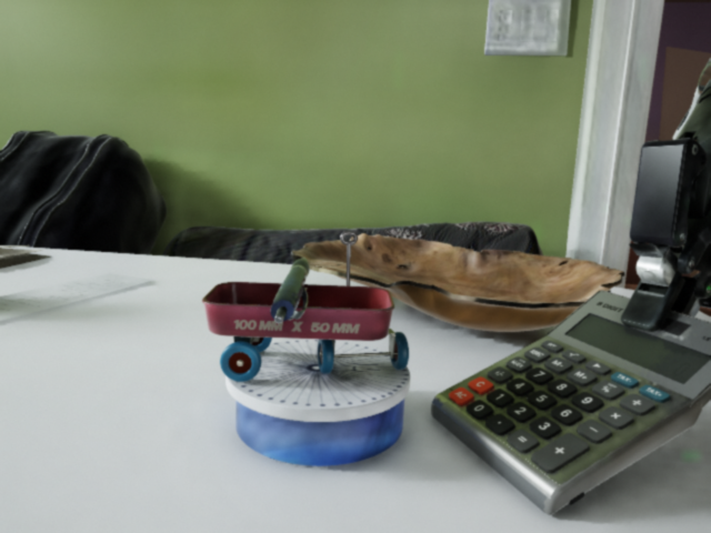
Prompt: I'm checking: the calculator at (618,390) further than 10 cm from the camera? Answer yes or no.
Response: yes

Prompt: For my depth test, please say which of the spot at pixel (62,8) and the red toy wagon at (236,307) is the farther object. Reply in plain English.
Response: Comparing the spot at pixel (62,8) with the red toy wagon at (236,307), the object at greater depth is the spot at pixel (62,8).

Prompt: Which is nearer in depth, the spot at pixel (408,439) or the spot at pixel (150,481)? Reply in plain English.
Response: Between the spot at pixel (150,481) and the spot at pixel (408,439), the nearer to the camera turns out to be the spot at pixel (150,481).

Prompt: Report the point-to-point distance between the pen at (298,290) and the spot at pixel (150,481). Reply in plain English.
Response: As the crow flies, the pen at (298,290) to the spot at pixel (150,481) is 11.1 cm.

